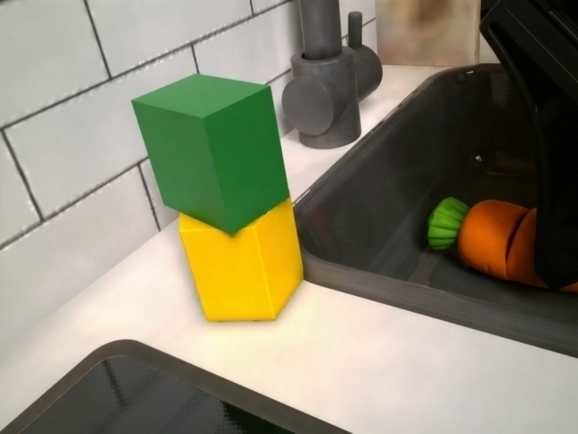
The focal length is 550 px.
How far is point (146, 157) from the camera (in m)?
0.242
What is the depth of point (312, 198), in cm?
25.2
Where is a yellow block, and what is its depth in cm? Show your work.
Pixel: (242, 282)
Endpoints: (191, 273), (300, 250)
Size in pixels = √((300 - 191)² + (273 - 250)²) = 111 px
True size ≈ 4.1 cm
Depth = focal length × true size / size in pixels = 550 × 4.1 / 111 = 20.3 cm
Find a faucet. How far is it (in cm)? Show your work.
Pixel: (329, 119)
Endpoints: (314, 148), (335, 56)
Size in pixels = √((335 - 314)² + (148 - 56)²) = 94 px
True size ≈ 5.1 cm
Depth = focal length × true size / size in pixels = 550 × 5.1 / 94 = 29.8 cm
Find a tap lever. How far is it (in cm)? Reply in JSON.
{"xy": [357, 34], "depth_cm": 31.5}
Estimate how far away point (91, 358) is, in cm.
18.6
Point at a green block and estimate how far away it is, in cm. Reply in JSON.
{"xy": [187, 126], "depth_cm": 15.7}
